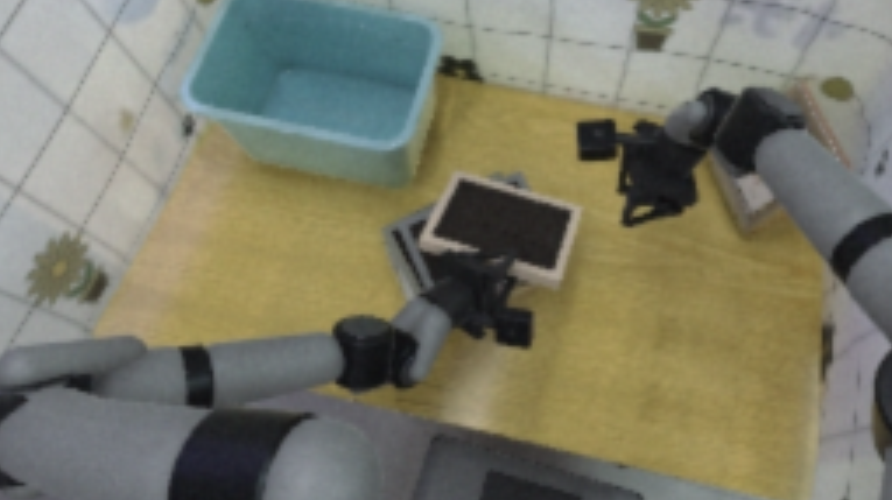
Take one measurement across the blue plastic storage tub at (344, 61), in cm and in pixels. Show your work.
Actual span ≈ 32.3 cm
Edges: (193, 59), (433, 107)
Apparent span = sqrt((433 - 193)^2 + (107 - 59)^2) = 245 px
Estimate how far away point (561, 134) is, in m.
1.091
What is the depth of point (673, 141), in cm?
70.3
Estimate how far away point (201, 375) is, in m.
0.595
